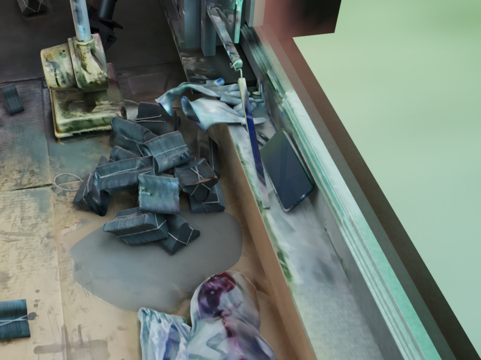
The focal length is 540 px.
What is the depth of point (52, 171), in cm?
124.5
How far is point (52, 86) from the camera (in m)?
1.238
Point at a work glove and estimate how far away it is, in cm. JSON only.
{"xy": [205, 111], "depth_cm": 113.4}
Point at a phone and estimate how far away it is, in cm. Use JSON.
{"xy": [298, 179], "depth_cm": 98.9}
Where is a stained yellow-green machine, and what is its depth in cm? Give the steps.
Location: (73, 81)
Opposite edges: (44, 73), (106, 62)
Size in pixels = √((106 - 44)² + (73 - 62)²) = 63 px
Actual size ≈ 13.8 cm
Depth = focal length × actual size / size in pixels = 540 × 13.8 / 63 = 118.3 cm
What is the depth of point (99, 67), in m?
1.216
